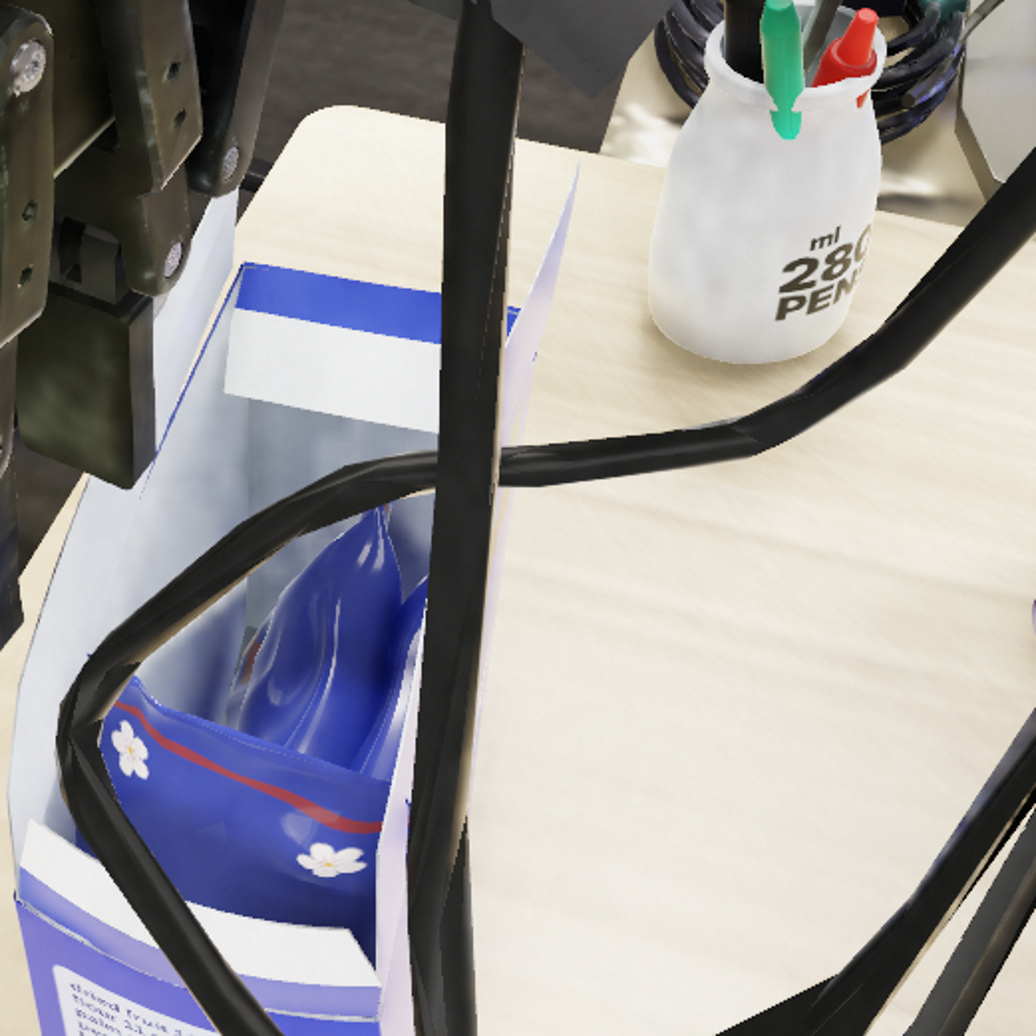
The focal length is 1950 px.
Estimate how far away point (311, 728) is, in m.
0.426
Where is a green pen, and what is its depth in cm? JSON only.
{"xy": [782, 88], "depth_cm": 54.1}
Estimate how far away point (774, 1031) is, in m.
0.146
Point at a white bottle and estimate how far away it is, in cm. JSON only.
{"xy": [772, 295], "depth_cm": 58.5}
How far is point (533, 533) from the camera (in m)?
0.560
